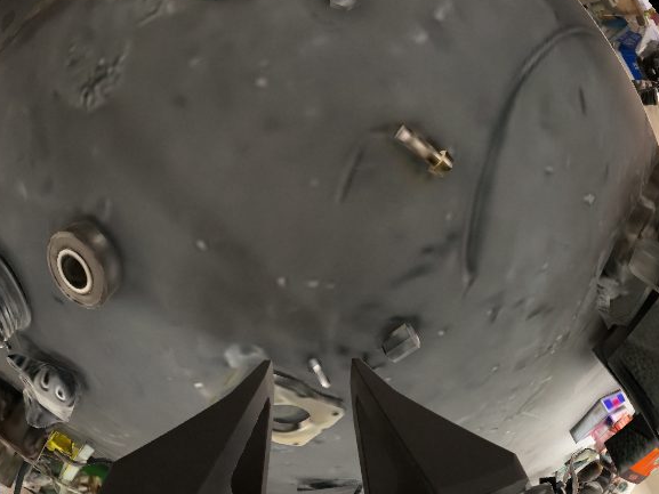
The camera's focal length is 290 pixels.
Tell me the distance between the camera and the brown bearing at pixel (x=96, y=249). In centimetres, please. A rough figure will do.
Answer: Looks like 8 cm.
Depth estimate for the light grey metal component at pixel (x=46, y=402), please. In centimetres, please. A rough figure will do.
Answer: It's 10 cm away.
Identify the one closer to the camera: the surface at (x=57, y=416) or the surface at (x=97, y=290).
Answer: The surface at (x=97, y=290) is closer to the camera.
distance camera the cream plate at pixel (x=294, y=432)
In centimetres, please. A rough figure will do.
Answer: About 13 cm.
How far back from the lens is the surface at (x=604, y=412), in centimetres? A rough figure will do.
Answer: I'd say 17 cm.
